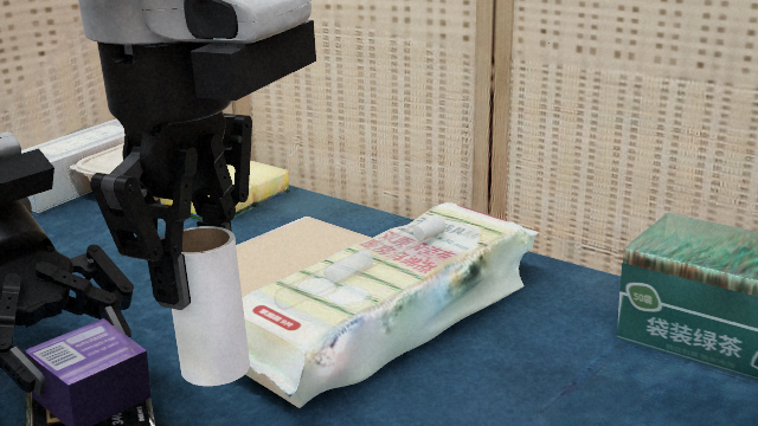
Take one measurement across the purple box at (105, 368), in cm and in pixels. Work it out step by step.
Physical size: about 9.8 cm
Edge pixels: (33, 398), (146, 352)
Size in the image = sqrt((146 - 33)^2 + (398 - 352)^2) = 122 px
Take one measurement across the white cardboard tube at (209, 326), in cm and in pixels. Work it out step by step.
Physical size: about 10.6 cm
Edge pixels: (197, 227), (216, 385)
Size in the image = sqrt((216 - 197)^2 + (385 - 227)^2) = 159 px
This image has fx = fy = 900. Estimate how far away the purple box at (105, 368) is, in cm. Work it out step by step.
Distance = focal length * physical size / size in the image = 900 * 9.8 / 122 = 72.3 cm
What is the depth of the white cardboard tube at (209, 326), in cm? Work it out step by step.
Distance = focal length * physical size / size in the image = 900 * 10.6 / 159 = 60.0 cm
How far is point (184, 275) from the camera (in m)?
0.565
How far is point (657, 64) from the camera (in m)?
1.267
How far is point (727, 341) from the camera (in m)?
0.793
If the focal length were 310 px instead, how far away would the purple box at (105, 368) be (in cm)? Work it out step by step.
Distance = focal length * physical size / size in the image = 310 * 9.8 / 122 = 24.9 cm
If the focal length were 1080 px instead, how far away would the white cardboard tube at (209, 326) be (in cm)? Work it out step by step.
Distance = focal length * physical size / size in the image = 1080 * 10.6 / 159 = 72.0 cm
